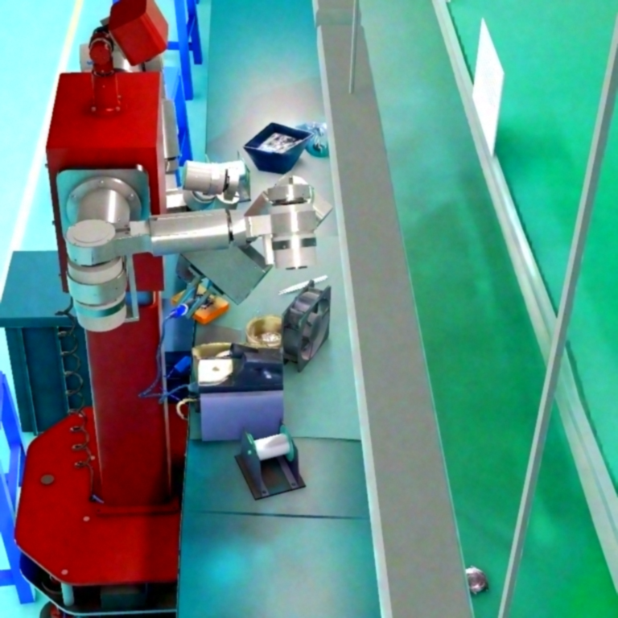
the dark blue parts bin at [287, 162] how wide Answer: The dark blue parts bin at [287, 162]: about 0.1 meters.
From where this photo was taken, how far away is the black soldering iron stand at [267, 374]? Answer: I'd estimate 2.0 meters.
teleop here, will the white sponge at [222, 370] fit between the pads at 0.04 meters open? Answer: no
